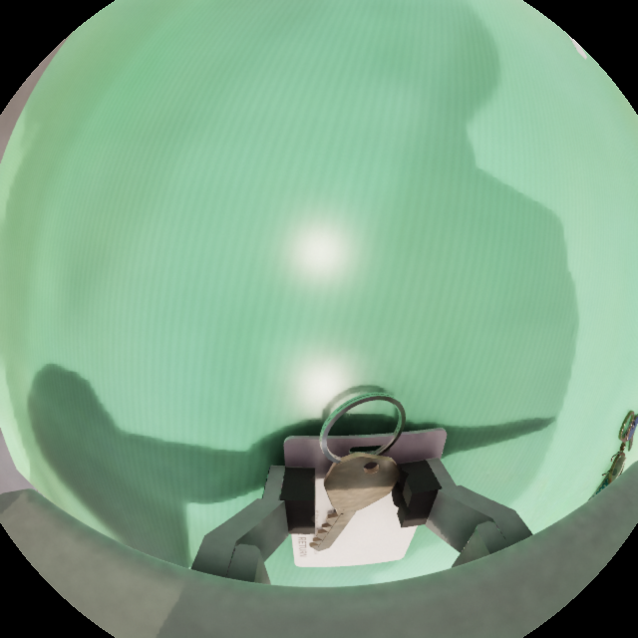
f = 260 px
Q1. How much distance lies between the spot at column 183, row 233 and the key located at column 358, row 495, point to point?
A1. 100 mm.

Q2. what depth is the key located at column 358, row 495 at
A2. 73 mm.

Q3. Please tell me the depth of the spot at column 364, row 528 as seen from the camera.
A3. 81 mm.

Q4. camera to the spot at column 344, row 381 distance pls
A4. 75 mm.

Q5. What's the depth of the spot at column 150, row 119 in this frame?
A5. 61 mm.

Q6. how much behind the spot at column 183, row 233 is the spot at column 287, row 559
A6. 21 mm.

